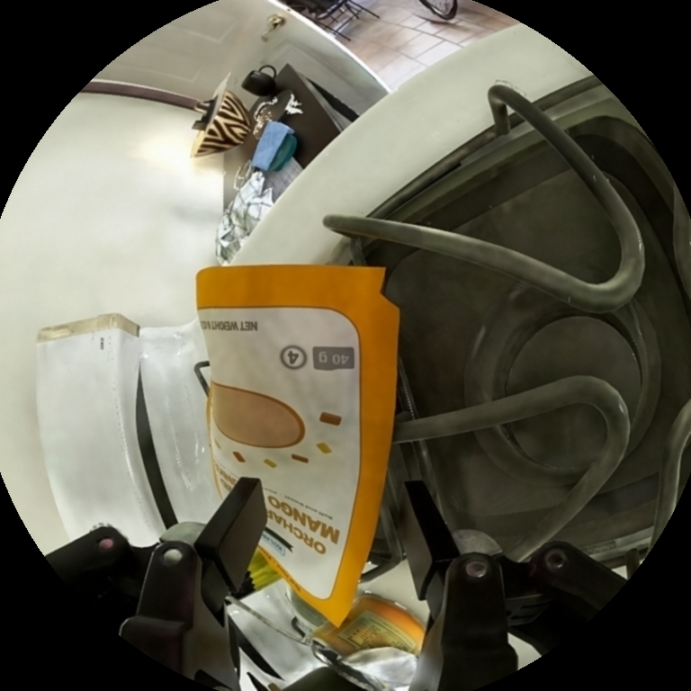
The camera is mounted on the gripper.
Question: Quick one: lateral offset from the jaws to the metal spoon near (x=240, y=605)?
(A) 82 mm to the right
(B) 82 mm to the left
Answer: (B) 82 mm to the left

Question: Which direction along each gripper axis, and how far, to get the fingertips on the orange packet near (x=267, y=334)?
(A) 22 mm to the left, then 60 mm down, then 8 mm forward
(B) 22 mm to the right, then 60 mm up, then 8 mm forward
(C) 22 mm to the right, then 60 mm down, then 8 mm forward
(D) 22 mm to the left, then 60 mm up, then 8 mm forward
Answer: (D) 22 mm to the left, then 60 mm up, then 8 mm forward

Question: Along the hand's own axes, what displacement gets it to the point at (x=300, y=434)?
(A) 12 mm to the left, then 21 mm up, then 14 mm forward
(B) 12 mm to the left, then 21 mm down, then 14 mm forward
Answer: (A) 12 mm to the left, then 21 mm up, then 14 mm forward

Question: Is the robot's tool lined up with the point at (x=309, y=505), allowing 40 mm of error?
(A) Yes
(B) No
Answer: (A) Yes

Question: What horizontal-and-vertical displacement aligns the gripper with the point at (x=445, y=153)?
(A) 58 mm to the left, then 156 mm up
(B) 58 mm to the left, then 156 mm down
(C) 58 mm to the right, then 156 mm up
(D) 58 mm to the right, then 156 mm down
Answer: (C) 58 mm to the right, then 156 mm up

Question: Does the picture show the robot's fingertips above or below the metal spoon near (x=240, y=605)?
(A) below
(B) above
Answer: (B) above

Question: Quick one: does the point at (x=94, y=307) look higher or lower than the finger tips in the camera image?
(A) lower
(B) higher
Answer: (B) higher

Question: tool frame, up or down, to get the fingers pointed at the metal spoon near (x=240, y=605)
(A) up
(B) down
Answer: (B) down

